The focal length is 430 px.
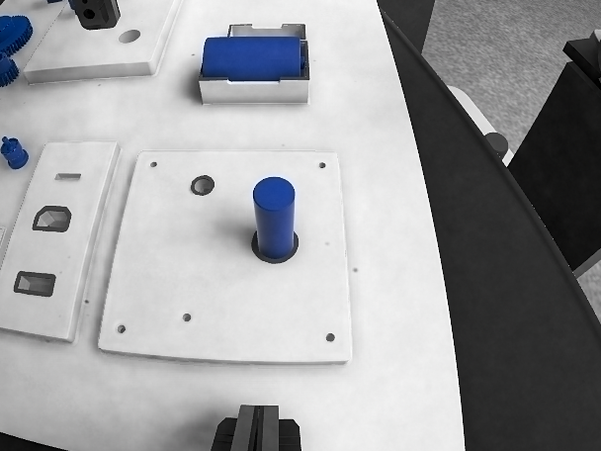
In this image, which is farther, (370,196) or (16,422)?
(370,196)

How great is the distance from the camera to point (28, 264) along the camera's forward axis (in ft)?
0.602

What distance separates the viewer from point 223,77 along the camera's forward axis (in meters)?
0.235

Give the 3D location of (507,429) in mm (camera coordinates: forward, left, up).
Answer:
(167, -95, -97)

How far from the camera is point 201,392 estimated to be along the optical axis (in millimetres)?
169

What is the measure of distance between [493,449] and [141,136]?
0.250 metres

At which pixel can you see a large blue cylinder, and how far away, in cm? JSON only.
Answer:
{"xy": [250, 52], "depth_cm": 23.1}

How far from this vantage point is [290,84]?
0.783 ft

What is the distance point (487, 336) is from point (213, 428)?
5.23 inches

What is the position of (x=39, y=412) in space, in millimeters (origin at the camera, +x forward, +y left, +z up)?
(156, 117, -89)

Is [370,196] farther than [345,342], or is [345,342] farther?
[370,196]

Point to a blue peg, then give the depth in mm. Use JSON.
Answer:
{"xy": [273, 213], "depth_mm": 158}

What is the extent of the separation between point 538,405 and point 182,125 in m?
0.247

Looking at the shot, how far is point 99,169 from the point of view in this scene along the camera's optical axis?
214mm

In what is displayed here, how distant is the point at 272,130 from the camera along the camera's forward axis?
0.793 ft

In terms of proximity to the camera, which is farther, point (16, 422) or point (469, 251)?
point (469, 251)

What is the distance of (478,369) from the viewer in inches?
7.19

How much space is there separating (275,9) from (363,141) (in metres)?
0.152

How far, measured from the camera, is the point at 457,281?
20.5 cm
